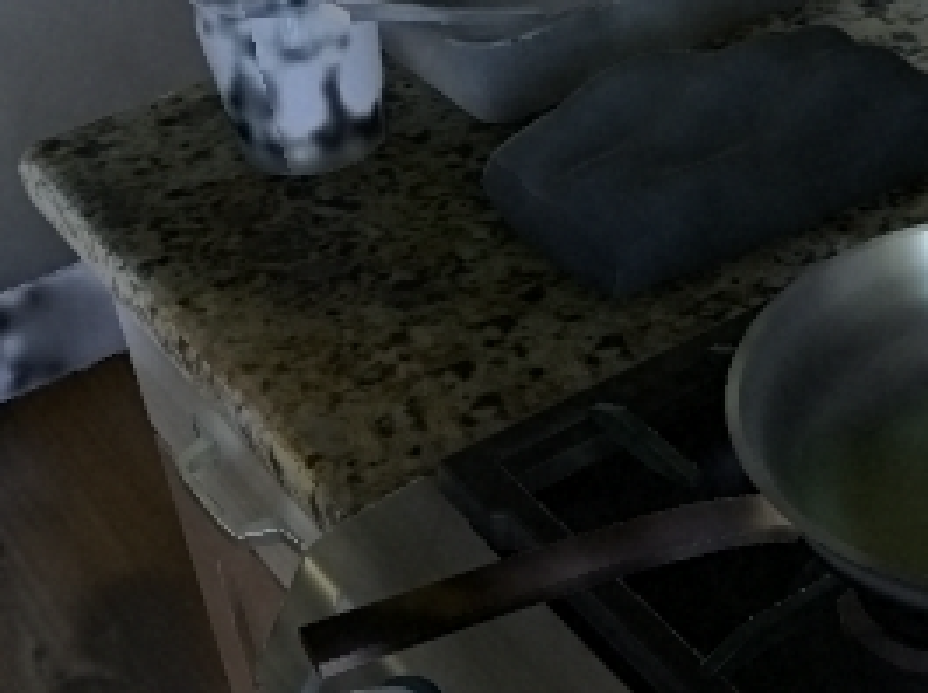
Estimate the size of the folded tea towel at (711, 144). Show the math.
Physical span ≈ 21.5 cm
Opposite edges: (512, 224), (913, 64)
Apparent span = √((913 − 512)² + (224 − 64)²) = 432 px
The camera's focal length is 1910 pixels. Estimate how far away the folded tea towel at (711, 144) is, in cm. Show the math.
Depth = focal length × physical span ÷ apparent span = 1910 × 21.5 ÷ 432 = 95.1 cm
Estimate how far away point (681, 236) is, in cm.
87.3
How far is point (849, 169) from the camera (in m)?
0.908
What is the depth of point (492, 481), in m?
0.739
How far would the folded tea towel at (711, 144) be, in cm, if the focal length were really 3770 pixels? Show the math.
Depth = focal length × physical span ÷ apparent span = 3770 × 21.5 ÷ 432 = 187.6 cm
